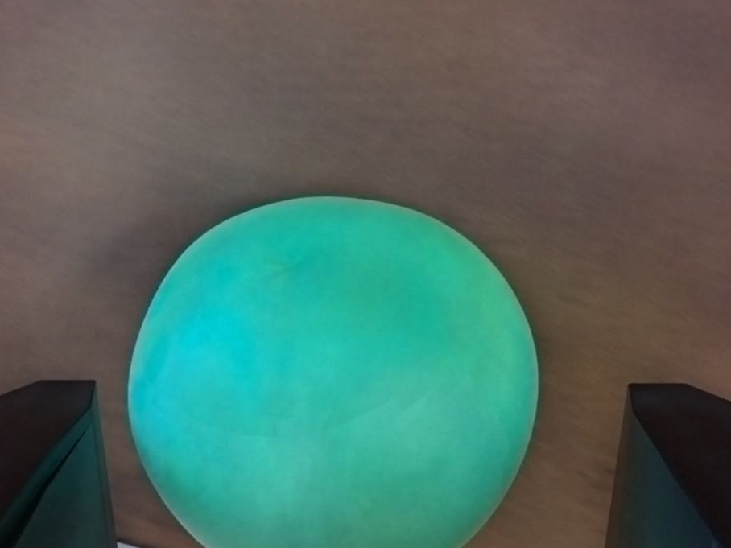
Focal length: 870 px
Looking at pixel (487, 230) and pixel (349, 209), the one further back is pixel (487, 230).
Looking at the green toy @ (257, 389) and pixel (576, 319), the one further back is pixel (576, 319).
Looking at pixel (675, 274) and pixel (187, 260), the one further back is pixel (675, 274).
